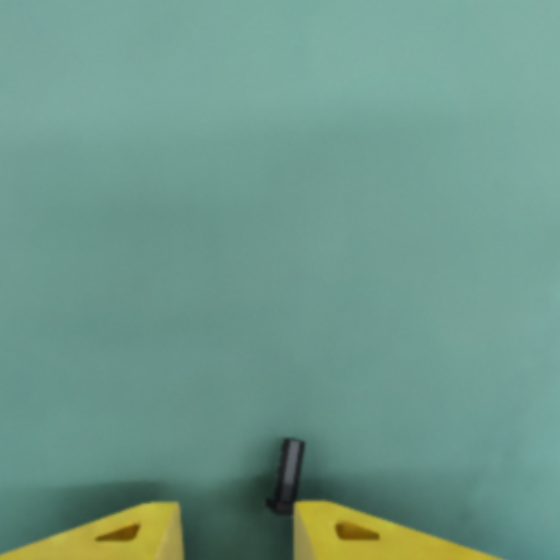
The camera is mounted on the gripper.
How far away from the viewer does the black screw at x=287, y=500 sit?
[A] 6.6 centimeters
[B] 9.3 centimeters
B
What's the distance from my viewpoint to pixel x=416, y=42?
[A] 5.7 centimeters
[B] 10.2 centimeters
[C] 3.2 centimeters
[D] 18.3 centimeters
B
Give me the depth of pixel x=475, y=214.
[A] 2.4 centimeters
[B] 4.9 centimeters
[C] 10.3 centimeters
C
